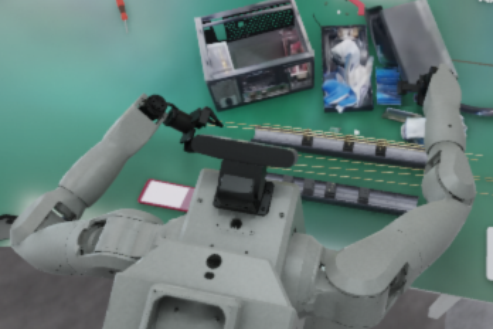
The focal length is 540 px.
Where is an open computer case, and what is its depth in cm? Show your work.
Pixel: (231, 77)
Endpoints: (202, 66), (308, 39)
Size in pixels = √((308 − 202)² + (66 − 39)²) = 109 px
Physical size ≈ 35.5 cm
Depth = focal length × physical size ÷ size in pixels = 540 × 35.5 ÷ 109 = 175.9 cm
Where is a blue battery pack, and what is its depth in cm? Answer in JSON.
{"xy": [390, 80], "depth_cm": 185.3}
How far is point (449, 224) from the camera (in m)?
1.13
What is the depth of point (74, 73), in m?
1.94
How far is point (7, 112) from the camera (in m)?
1.86
